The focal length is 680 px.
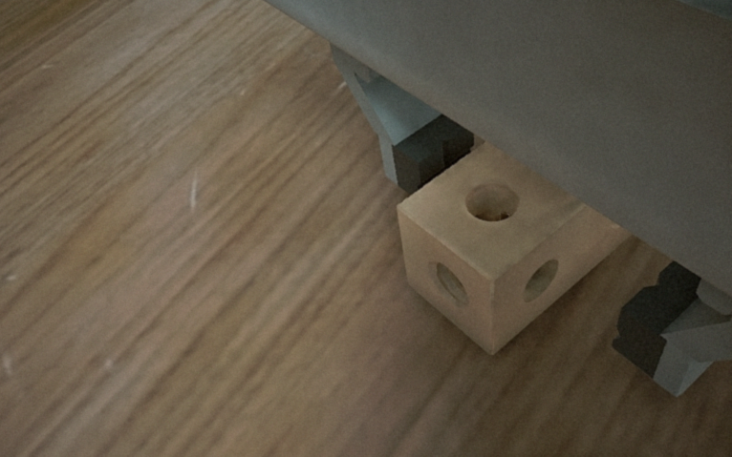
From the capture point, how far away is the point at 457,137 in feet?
0.524

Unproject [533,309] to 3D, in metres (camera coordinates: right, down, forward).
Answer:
(0.039, 0.019, 0.157)

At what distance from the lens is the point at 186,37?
0.263m

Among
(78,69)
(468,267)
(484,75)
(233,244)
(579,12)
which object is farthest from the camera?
(78,69)

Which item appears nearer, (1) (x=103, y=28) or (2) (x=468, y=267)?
(2) (x=468, y=267)

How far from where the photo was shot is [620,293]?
163mm

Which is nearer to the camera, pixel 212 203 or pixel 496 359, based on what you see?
pixel 496 359

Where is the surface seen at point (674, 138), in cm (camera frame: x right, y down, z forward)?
(3.6, -1.0, 7.8)

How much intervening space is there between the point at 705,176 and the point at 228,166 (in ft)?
0.516

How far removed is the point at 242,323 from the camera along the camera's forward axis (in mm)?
172

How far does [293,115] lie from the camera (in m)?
0.223

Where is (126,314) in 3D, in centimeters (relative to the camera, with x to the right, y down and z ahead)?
(-6.3, 2.3, 17.9)

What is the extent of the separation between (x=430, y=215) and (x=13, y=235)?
133 mm

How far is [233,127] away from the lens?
0.734 ft

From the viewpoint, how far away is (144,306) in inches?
7.08

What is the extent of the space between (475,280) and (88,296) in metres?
0.108

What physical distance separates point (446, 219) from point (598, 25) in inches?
2.81

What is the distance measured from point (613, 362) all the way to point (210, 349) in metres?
0.095

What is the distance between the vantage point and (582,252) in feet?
0.516

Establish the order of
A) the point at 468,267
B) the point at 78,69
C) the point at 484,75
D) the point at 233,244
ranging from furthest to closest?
the point at 78,69
the point at 233,244
the point at 468,267
the point at 484,75

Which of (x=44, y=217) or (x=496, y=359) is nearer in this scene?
(x=496, y=359)

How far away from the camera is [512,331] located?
156 millimetres

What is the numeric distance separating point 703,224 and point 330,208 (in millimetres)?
123
